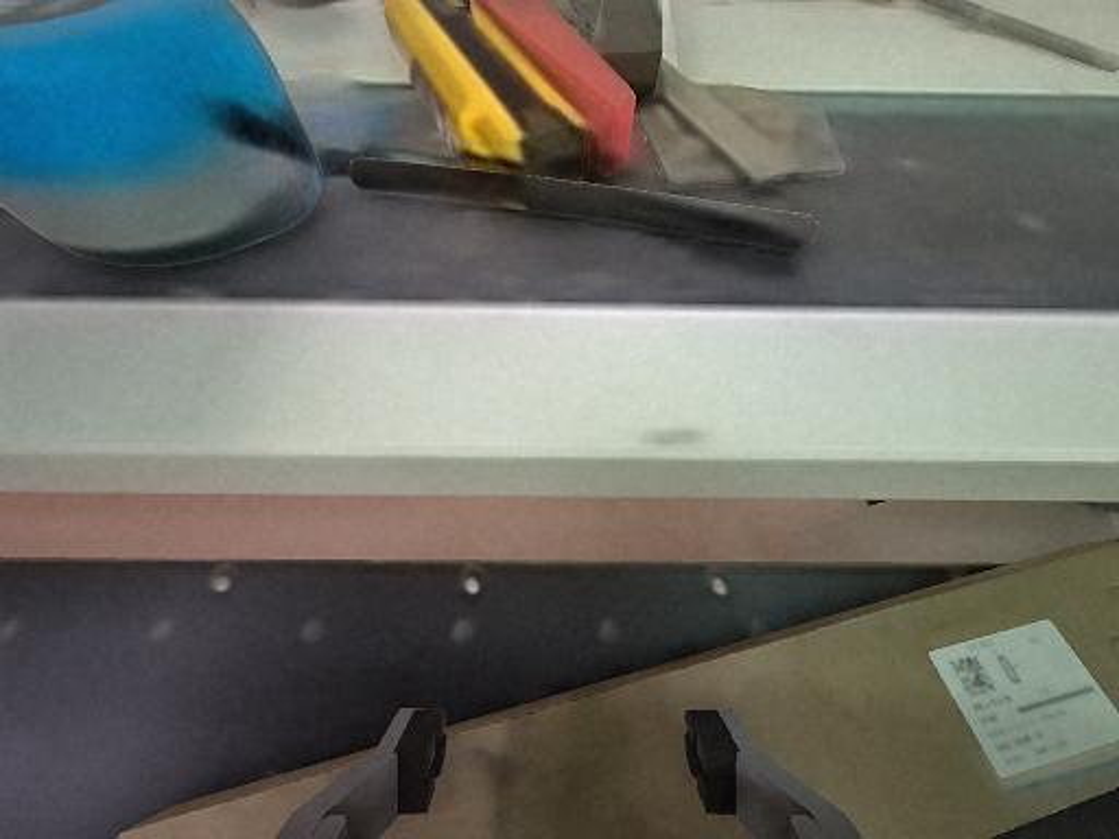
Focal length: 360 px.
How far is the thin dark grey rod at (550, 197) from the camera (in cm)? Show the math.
Real size ≈ 12.7 cm
Edges: (349, 169), (816, 234)
Size in pixels = √((816 − 349)² + (234 − 169)²) = 472 px
Distance = focal length × real size / size in pixels = 360 × 12.7 / 472 = 9.7 cm
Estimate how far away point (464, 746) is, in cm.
13.7
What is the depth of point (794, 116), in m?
0.131
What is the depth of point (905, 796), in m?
0.132
